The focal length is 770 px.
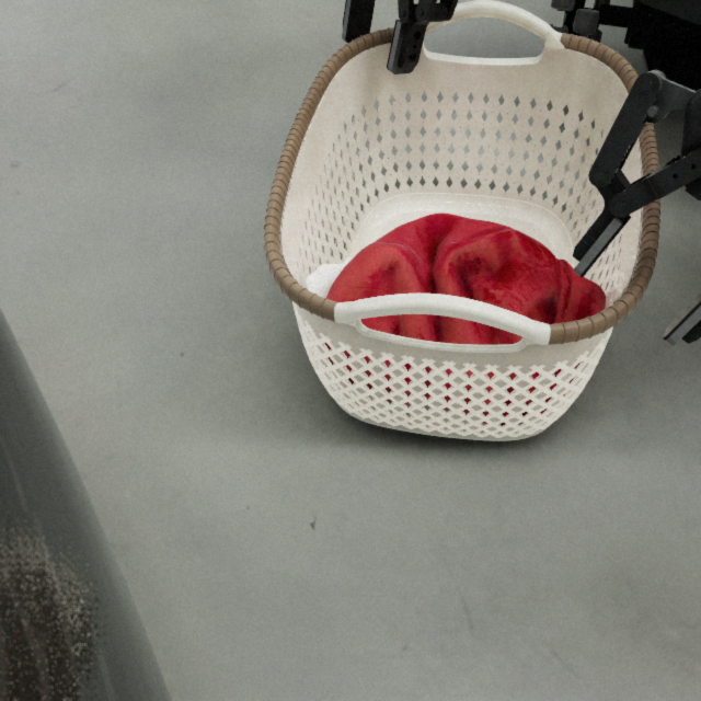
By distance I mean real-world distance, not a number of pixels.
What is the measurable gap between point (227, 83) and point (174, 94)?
57 millimetres

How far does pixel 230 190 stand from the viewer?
2.368 feet

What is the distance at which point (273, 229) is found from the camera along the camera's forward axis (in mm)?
458

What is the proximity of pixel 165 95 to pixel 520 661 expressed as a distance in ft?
2.162

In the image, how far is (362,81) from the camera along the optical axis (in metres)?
0.596

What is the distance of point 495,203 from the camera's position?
0.677 meters

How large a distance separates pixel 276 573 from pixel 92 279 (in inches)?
12.49

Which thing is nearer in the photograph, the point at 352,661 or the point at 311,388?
the point at 352,661

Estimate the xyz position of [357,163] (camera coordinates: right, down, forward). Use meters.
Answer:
(0.006, -0.156, 0.640)

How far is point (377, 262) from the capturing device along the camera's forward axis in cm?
50.0

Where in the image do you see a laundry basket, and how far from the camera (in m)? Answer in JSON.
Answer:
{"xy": [364, 76], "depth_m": 0.594}

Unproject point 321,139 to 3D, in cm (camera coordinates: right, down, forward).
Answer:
(-2.1, -15.3, 55.6)

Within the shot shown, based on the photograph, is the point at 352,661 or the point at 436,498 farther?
the point at 436,498

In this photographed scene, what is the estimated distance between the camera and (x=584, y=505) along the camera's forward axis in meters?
0.506

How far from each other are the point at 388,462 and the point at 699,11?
404 mm

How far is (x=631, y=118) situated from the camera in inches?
14.97

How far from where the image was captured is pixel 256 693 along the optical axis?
0.447 m

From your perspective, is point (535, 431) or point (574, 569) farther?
point (535, 431)
